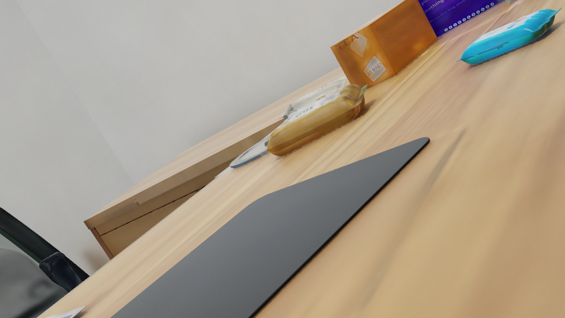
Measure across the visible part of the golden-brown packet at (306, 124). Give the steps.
True size: about 12.5 cm
Edge pixels: (267, 146), (364, 94)
Apparent size = sqrt((364 - 267)^2 + (146 - 94)^2) = 110 px
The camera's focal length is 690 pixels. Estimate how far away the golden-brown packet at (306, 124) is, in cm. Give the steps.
Depth = focal length * true size / apparent size = 690 * 12.5 / 110 = 78.4 cm
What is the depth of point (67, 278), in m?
1.204
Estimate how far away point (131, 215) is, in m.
1.587
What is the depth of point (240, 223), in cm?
58.0
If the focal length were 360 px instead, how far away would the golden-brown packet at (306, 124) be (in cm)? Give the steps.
Depth = focal length * true size / apparent size = 360 * 12.5 / 110 = 40.9 cm
